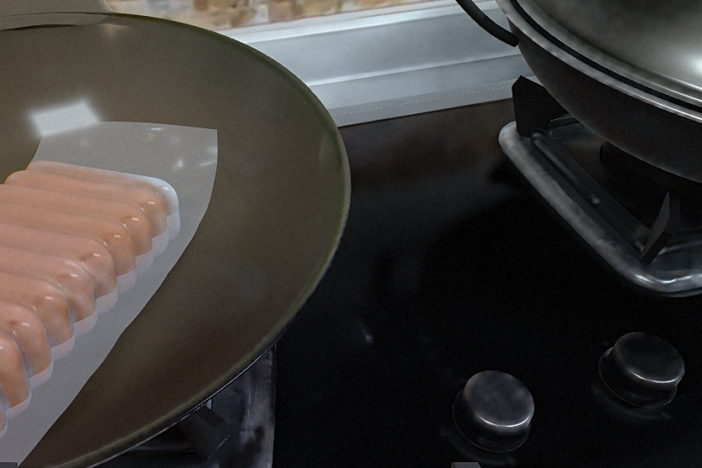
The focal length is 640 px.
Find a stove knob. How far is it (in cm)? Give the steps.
Pixel: (501, 403)
Opposite edges: (481, 436), (511, 375)
Apparent size = √((511 − 481)² + (436 − 375)²) = 68 px
True size ≈ 4.3 cm
Depth = focal length × true size ÷ apparent size = 640 × 4.3 ÷ 68 = 40.5 cm
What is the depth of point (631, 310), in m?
0.47
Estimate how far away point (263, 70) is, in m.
0.40
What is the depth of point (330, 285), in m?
0.48
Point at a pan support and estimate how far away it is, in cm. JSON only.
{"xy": [525, 96], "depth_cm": 58.9}
